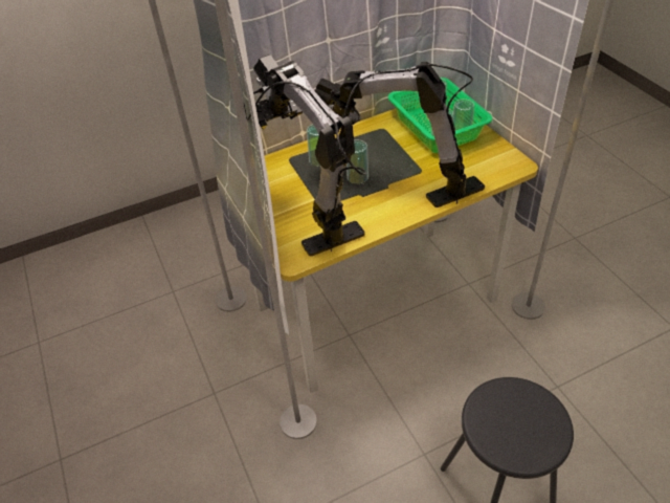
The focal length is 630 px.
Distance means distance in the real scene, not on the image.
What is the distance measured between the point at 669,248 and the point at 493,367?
1.10m

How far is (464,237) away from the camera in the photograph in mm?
3025

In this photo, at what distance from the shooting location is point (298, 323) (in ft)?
7.12

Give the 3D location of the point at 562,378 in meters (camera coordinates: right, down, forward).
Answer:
(0.891, 0.498, 2.459)

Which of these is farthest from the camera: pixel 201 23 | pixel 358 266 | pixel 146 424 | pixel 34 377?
pixel 358 266

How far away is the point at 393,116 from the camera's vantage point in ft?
8.10

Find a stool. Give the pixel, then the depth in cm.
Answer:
[520,419], 184.5 cm

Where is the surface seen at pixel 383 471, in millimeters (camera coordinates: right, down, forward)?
(173, 781, 2237)

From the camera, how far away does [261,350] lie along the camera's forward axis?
2.63 m

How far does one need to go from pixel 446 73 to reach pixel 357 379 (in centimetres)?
125.7

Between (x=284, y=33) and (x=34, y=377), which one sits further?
(x=34, y=377)

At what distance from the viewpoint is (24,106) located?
264.3 centimetres

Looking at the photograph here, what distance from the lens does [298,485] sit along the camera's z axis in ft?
7.27

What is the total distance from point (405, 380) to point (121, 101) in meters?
1.74

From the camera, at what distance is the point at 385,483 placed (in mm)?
2205

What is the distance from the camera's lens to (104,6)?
2.53 metres

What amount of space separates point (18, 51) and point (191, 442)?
5.501 ft

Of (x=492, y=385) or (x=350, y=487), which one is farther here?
(x=350, y=487)
